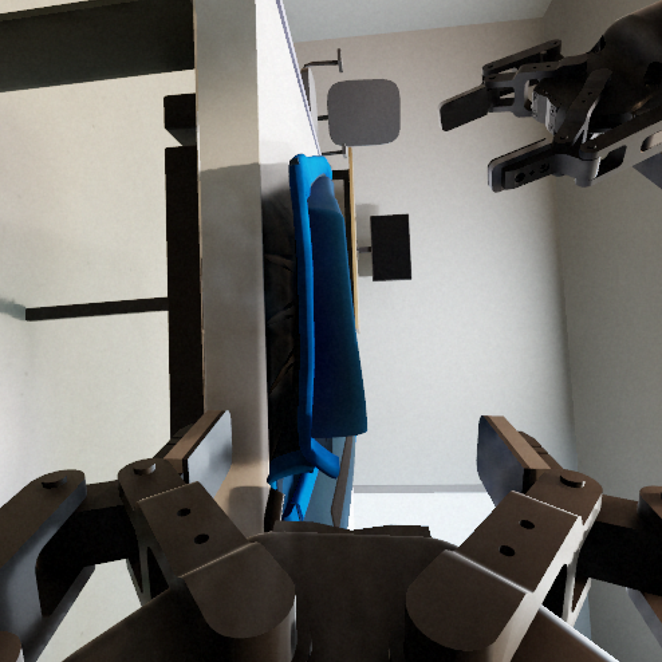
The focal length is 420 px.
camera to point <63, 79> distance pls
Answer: 22.7 centimetres, roughly.
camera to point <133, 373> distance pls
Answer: 140.1 centimetres, roughly.
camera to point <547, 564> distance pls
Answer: 6.4 centimetres, roughly.
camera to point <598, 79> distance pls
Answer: 26.5 centimetres, roughly.
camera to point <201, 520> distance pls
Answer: 7.5 centimetres, roughly.
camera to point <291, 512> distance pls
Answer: 18.6 centimetres, roughly.
